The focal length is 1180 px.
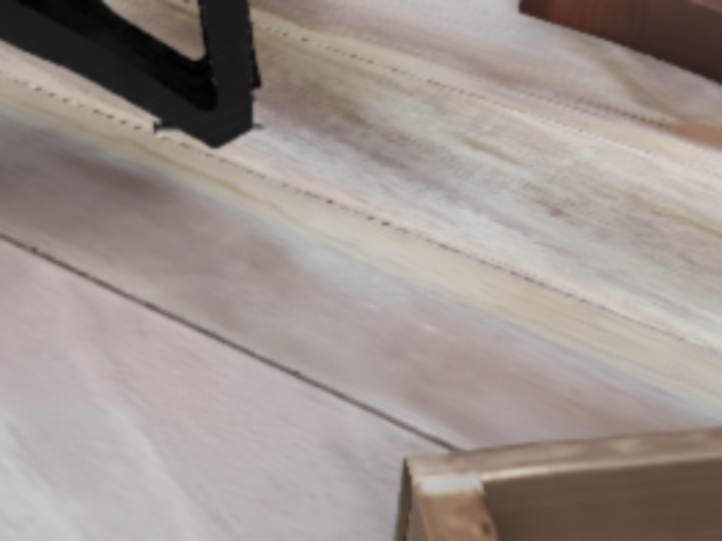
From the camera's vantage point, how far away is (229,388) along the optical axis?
247mm

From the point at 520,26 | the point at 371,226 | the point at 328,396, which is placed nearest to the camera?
the point at 328,396

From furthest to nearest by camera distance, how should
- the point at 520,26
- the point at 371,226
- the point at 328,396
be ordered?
the point at 520,26 > the point at 371,226 > the point at 328,396

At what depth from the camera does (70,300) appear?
0.267 meters

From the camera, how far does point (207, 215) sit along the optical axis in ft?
0.967

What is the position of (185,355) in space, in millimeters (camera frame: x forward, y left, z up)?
(254, 38, -18)

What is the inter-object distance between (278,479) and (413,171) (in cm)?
11.3

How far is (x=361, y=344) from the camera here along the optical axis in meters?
0.259

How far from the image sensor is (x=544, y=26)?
38.5 centimetres

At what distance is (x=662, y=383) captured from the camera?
0.254 meters

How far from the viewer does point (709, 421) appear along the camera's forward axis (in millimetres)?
246

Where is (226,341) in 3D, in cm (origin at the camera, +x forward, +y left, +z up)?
(25.9, 3.0, -1.6)

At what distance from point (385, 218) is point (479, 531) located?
17.5 cm

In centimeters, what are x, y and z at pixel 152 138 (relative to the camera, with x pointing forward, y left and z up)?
(32.2, 5.7, 3.6)

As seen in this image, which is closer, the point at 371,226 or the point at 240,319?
the point at 240,319

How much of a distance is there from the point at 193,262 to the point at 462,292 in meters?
0.064

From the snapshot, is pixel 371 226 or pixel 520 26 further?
pixel 520 26

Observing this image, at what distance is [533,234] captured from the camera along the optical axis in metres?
0.294

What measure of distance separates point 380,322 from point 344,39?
0.137 meters

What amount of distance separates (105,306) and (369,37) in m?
0.149

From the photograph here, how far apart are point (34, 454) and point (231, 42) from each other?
0.091 m

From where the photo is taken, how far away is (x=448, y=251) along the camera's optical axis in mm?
288
